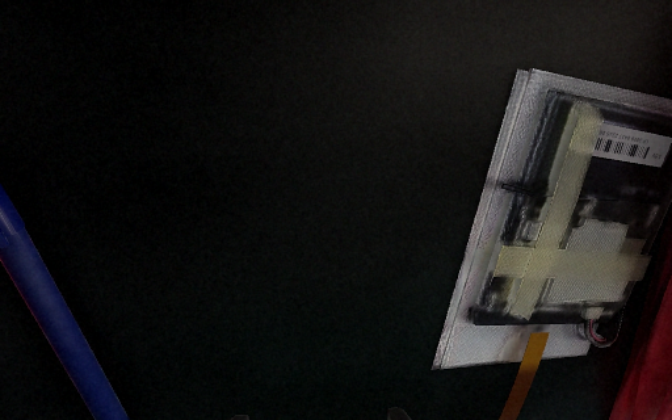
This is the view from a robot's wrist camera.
- gripper translation to the blue marker pen seen at 28,276 (cm; count left and up and forward as positive): (+9.0, +0.9, +5.5)
- the electronic module seen at 586,162 lateral side relative to the gripper: right
- the spot at pixel 226,374 along-axis offset from the gripper tips (cm): 8.5
